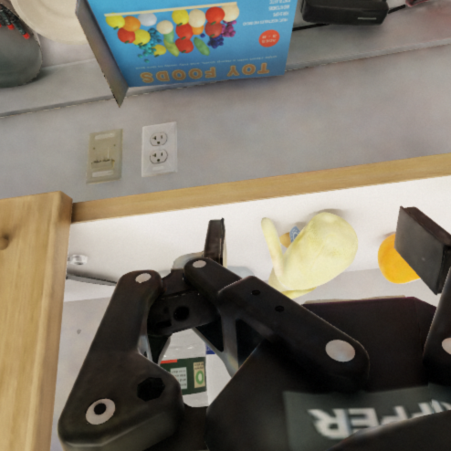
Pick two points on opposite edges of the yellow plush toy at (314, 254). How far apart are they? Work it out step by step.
True size ≈ 7.0 cm
Opposite edges: (271, 258), (356, 252)
Size in pixels = √((356 - 271)² + (258 - 252)²) = 85 px
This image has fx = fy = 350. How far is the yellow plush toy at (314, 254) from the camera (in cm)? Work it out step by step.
Distance = focal length · true size / size in pixels = 350 · 7.0 / 85 = 28.8 cm
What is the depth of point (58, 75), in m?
0.769
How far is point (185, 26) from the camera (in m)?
0.508
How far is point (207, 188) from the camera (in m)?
0.263
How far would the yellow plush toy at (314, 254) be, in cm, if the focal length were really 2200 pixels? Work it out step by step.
Distance = focal length · true size / size in pixels = 2200 · 7.0 / 85 = 181.2 cm
